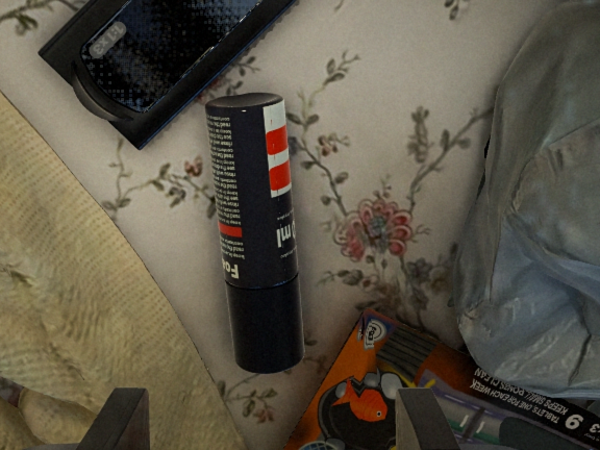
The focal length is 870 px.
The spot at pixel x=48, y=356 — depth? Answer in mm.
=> 378 millimeters.
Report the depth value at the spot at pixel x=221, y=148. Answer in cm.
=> 37.2 centimeters.
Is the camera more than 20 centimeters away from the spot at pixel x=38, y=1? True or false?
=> True.
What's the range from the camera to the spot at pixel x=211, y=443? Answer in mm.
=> 432 millimeters.
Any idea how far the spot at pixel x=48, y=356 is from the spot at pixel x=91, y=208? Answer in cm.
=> 6.8 centimeters.
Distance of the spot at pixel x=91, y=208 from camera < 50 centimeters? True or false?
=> True.
